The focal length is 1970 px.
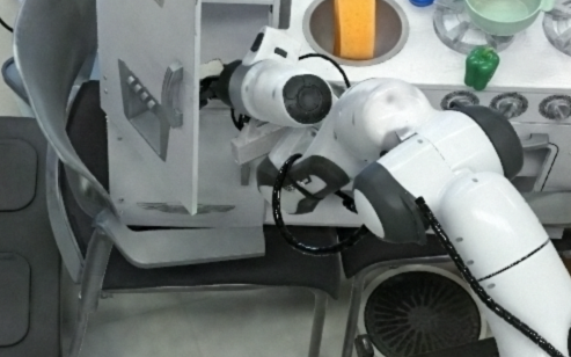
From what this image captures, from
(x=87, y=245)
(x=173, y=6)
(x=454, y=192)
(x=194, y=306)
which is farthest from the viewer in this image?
(x=194, y=306)

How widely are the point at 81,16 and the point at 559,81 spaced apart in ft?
2.682

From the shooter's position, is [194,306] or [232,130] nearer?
[232,130]

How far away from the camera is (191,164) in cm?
281.9

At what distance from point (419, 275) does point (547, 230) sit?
0.603m

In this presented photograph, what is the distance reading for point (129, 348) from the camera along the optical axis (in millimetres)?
3701

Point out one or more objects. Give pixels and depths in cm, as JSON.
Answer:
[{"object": "chair", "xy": [39, 49], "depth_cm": 317.6}]

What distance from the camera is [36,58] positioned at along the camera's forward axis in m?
3.157

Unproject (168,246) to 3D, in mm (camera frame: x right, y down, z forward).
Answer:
(-182, 105, 3061)

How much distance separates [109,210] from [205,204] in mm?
192

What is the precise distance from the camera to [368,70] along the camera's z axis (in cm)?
298.7

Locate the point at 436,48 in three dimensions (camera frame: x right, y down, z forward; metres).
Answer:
(0.230, -0.199, 3.021)

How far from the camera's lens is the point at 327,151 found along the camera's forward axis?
256.4 centimetres

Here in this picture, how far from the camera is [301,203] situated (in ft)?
8.907

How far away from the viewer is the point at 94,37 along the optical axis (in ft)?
11.040

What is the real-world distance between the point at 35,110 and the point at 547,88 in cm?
78.0

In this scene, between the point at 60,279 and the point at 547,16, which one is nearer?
the point at 547,16

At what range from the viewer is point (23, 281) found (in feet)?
11.245
